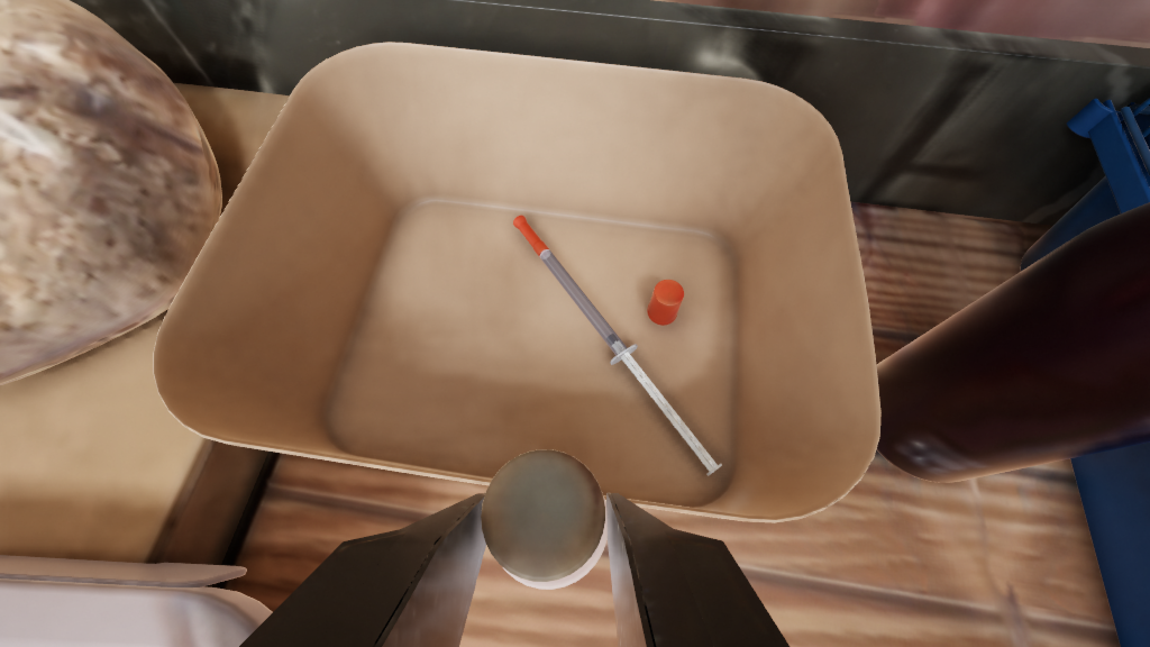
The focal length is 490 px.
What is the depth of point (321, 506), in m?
0.244
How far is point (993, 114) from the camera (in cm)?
25.8
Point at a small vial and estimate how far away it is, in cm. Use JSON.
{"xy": [521, 507], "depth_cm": 7.8}
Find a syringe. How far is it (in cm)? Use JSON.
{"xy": [578, 299], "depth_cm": 28.0}
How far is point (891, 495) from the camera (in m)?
0.248
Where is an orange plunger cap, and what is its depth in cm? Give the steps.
Location: (669, 297)
Edge pixels: (657, 324), (673, 279)
Span in the image = sqrt((673 - 657)**2 + (324 - 279)**2) = 48 px
True span ~ 2.8 cm
Distance from the camera = focal length * true span / span in the image = 490 * 2.8 / 48 = 28.6 cm
